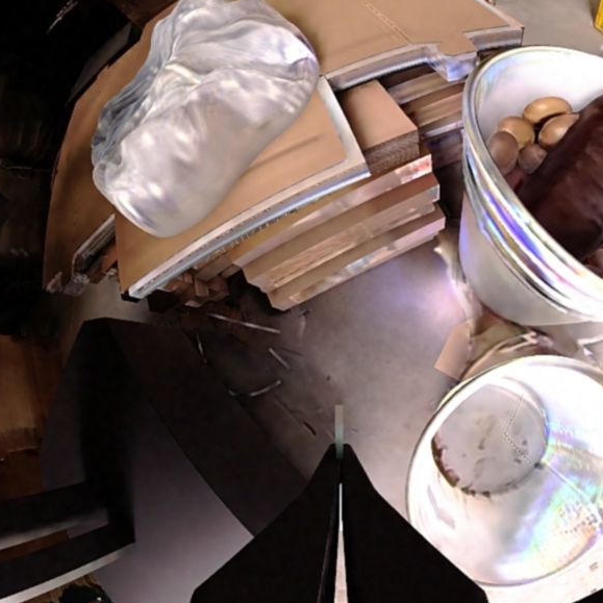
Which is at a greater distance from the camera, pixel (520, 29) or the brown cardboard sheet at (360, 6)? Answer: the brown cardboard sheet at (360, 6)
Determine whether the empty white bucket at (569, 478) is positioned farther from the camera than the crumpled clear plastic bag at (151, 133). Return a boolean. Answer: true
Can you tell if pixel (405, 227) is closer to the camera than pixel (525, 267)? Return a boolean. Answer: false
How far is it from the empty white bucket at (569, 478) over to the crumpled clear plastic bag at (151, 133) in meters? Answer: about 0.648 metres
